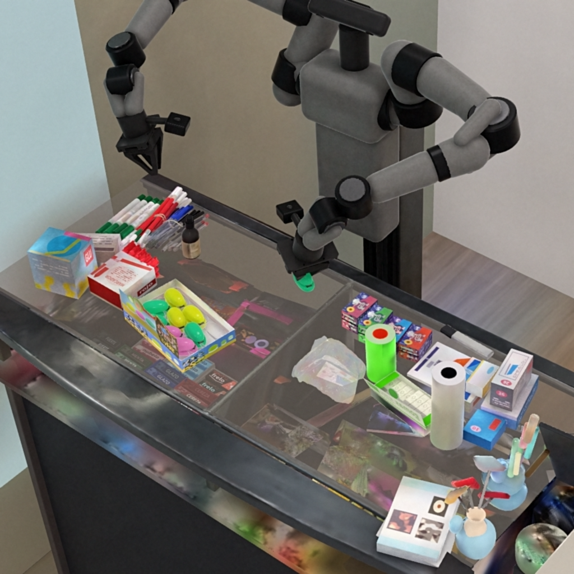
estimated depth of the cube-shaped box near 59,259: 2.55 m
camera range to the white roll near 444,387: 2.16 m
range to the green oval block near 197,337: 2.46 m
the spot at pixel 127,233 depth value: 2.72 m
the white roll near 444,387 → the cube-shaped box near 59,259 length: 0.84 m
the spot at pixel 95,275 observed depth: 2.59 m
3D dist the spot at pixel 389,330 to the green oval block near 197,337: 0.37 m
the spot at pixel 120,117 camera distance: 2.53 m
